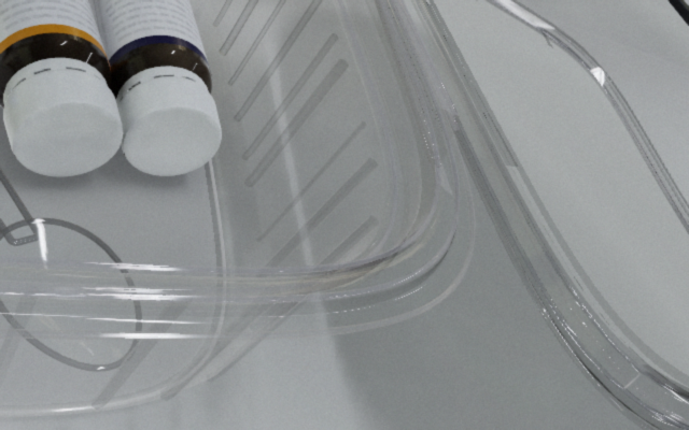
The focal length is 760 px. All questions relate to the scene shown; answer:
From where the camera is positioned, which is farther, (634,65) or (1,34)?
(634,65)

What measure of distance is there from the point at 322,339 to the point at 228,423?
0.101 ft

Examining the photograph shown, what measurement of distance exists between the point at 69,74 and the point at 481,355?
4.37 inches

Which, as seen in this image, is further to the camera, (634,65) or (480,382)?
(634,65)

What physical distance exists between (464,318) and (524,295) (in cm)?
2.5

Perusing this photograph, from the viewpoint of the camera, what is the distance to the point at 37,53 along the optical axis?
150 millimetres

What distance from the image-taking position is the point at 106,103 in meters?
0.149

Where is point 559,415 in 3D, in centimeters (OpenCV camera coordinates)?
(5.1, 4.7, 17.9)

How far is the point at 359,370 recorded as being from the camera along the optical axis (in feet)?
0.533

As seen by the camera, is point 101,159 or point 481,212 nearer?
point 101,159

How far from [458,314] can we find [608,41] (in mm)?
223

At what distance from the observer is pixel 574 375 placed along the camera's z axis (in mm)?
191

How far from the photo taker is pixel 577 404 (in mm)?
184

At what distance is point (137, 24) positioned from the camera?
0.552 feet

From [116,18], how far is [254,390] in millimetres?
89

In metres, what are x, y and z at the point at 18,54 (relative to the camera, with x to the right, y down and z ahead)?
(-0.064, -0.032, 0.149)

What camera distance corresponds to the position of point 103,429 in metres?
0.130

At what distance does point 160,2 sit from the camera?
17.4 centimetres

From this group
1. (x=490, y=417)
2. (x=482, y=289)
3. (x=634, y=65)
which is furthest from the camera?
(x=634, y=65)

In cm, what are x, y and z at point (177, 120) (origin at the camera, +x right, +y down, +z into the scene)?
(-3.5, -2.0, 15.8)

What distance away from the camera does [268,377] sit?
0.496 feet

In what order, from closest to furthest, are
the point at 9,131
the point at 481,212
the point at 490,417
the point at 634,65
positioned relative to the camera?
the point at 9,131, the point at 490,417, the point at 481,212, the point at 634,65

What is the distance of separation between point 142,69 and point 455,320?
9.4 cm
